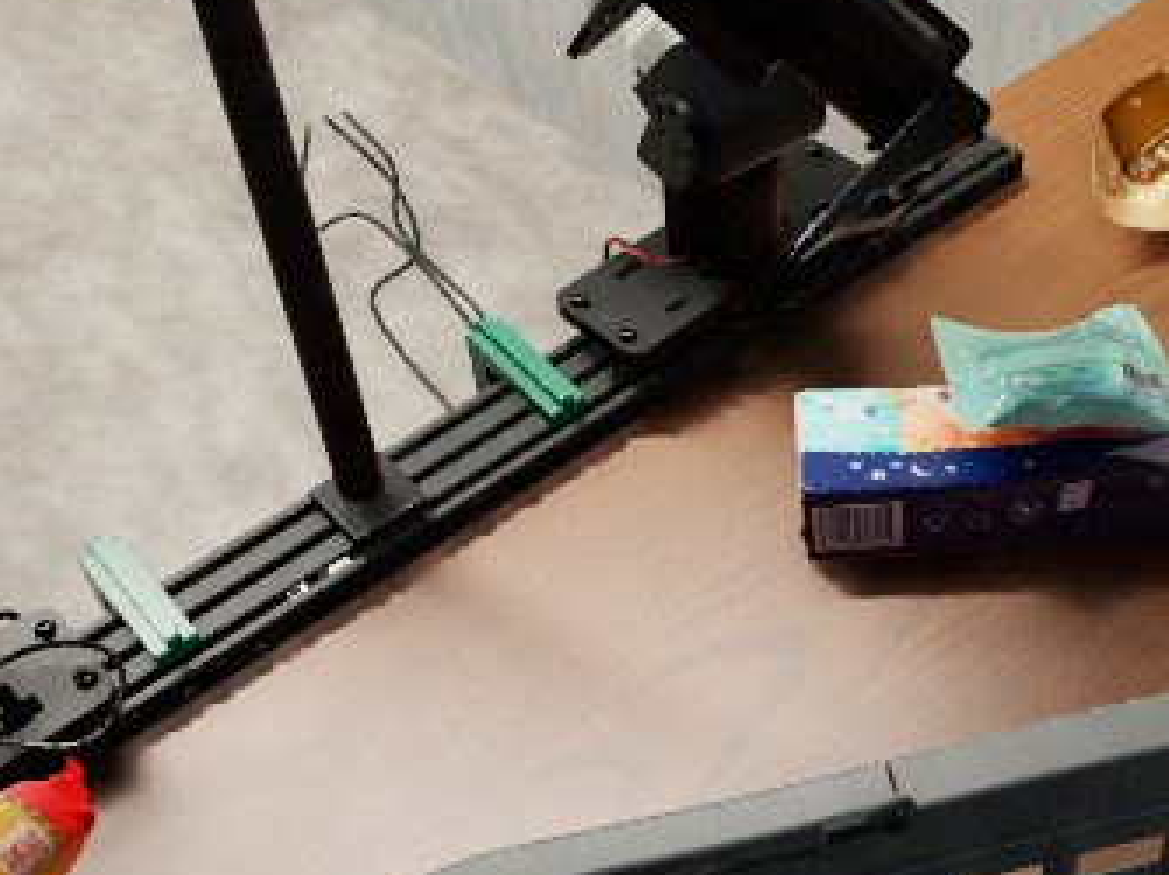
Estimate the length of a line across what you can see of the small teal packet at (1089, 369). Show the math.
Real span: about 11.1 cm
Endpoints: (945, 369), (1168, 369)
Span in pixels = 1168 - 945 = 223 px
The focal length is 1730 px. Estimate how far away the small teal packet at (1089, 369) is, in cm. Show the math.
Distance from the camera = focal length * real span / span in pixels = 1730 * 11.1 / 223 = 86.1 cm
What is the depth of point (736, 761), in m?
0.791
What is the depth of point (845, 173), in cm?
100.6
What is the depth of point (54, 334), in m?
2.091
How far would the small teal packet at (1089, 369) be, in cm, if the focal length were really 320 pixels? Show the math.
Distance from the camera = focal length * real span / span in pixels = 320 * 11.1 / 223 = 15.9 cm
